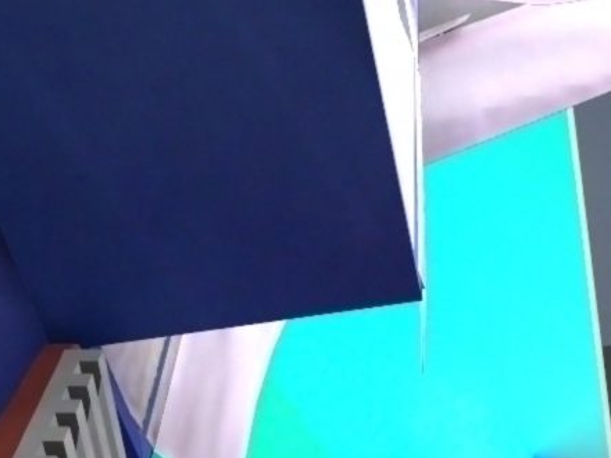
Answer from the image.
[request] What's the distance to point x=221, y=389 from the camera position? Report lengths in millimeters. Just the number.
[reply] 175
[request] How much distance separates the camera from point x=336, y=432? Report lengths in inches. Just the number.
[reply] 17.2
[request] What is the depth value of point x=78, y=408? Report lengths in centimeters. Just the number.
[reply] 11.2
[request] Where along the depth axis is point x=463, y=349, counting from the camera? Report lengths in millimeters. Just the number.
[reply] 430
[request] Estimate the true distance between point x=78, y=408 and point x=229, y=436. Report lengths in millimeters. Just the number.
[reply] 61
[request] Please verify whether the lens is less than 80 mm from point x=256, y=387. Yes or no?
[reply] no
